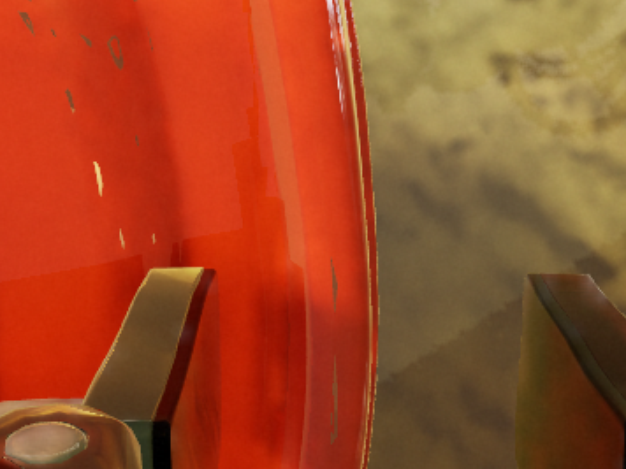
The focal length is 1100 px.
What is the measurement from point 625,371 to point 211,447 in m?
0.041

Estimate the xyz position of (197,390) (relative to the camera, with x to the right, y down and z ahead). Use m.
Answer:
(-0.010, 0.014, 0.096)

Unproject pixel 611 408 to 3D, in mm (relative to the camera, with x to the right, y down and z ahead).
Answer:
(22, 13, 82)

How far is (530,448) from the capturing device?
4.35 inches

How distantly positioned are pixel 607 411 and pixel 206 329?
0.038 m

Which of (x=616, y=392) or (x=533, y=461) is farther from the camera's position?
(x=533, y=461)

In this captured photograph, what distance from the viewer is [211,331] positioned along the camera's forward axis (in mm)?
107

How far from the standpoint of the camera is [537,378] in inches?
4.20

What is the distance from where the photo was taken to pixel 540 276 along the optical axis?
0.111 metres

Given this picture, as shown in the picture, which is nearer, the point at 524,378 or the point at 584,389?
the point at 584,389

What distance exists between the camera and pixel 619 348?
0.092 metres

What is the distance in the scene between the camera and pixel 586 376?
0.289 feet

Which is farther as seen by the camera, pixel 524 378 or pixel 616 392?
pixel 524 378

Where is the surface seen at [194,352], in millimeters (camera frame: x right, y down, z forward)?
(-10, 10, 92)

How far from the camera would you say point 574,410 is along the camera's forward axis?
93 mm

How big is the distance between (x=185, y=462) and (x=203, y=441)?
0.047 ft

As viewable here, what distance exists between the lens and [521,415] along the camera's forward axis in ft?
0.377

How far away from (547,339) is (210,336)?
0.104ft

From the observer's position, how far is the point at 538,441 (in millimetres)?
106

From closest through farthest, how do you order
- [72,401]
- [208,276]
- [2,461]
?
[2,461]
[72,401]
[208,276]

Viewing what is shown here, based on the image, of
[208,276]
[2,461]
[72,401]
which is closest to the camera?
[2,461]
